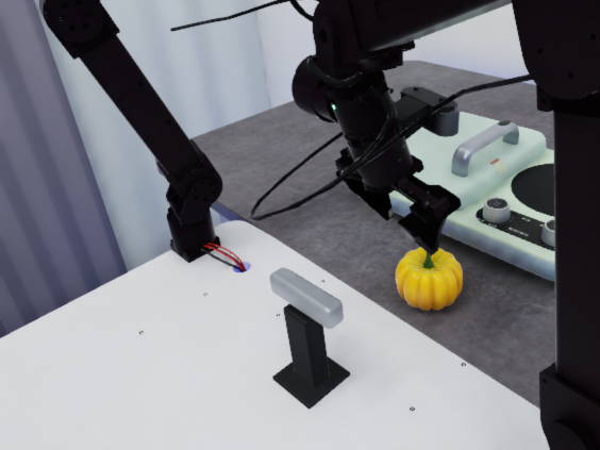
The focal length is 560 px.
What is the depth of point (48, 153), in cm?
164.8
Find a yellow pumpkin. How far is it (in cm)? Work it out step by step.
Location: (422, 283)
Endpoints: (395, 278), (462, 278)
Size in pixels = 462 - 395 = 67 px
Physical size ≈ 7.9 cm
Distance from the camera = focal length * physical size / size in pixels = 560 * 7.9 / 67 = 66.0 cm
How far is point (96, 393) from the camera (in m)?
0.600
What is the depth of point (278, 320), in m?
0.675
